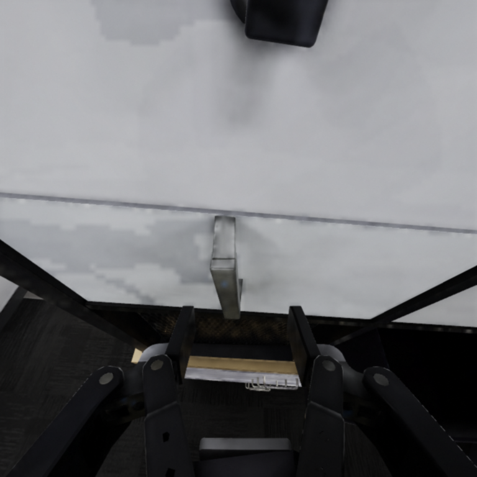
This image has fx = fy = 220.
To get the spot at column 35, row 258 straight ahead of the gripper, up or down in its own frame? Move up.
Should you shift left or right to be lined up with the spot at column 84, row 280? Left, judging by the image.
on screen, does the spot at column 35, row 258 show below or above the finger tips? In the image, the spot at column 35, row 258 is above the finger tips.
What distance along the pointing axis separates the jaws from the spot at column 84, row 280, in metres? About 0.055 m along the axis.
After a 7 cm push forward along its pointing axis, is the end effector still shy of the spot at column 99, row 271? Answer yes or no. No.
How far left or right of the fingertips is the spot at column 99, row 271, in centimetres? About 11.9 cm left.
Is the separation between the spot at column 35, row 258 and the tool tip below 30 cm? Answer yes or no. Yes.
